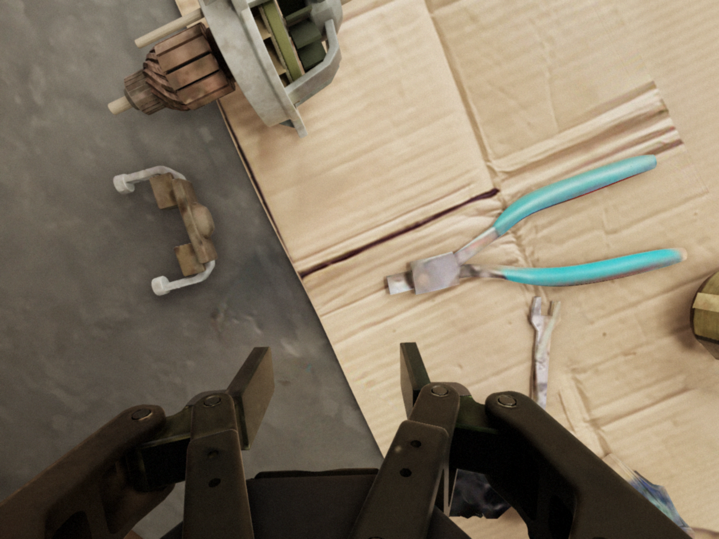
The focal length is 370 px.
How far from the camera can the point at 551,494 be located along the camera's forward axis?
8.4 cm

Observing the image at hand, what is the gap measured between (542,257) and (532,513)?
10.01 inches

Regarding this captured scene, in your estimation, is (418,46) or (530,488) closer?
(530,488)

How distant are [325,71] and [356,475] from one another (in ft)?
0.720

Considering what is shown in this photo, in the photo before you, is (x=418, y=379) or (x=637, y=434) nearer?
(x=418, y=379)

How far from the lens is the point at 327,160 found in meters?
0.299

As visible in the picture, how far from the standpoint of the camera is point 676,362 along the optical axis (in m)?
0.325

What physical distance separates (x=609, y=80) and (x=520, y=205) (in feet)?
0.403

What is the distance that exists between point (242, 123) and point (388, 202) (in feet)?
0.439

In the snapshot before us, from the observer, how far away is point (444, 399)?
0.349ft

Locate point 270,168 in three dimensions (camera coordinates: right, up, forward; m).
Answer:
(-0.073, 0.083, 0.299)

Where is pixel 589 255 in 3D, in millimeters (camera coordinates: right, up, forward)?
(196, 12, 312)

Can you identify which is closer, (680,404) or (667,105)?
(667,105)

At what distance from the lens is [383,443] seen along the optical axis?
1.078 feet

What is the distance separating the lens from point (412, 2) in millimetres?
286

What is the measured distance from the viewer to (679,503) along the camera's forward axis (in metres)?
0.341

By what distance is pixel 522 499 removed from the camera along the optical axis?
0.325ft
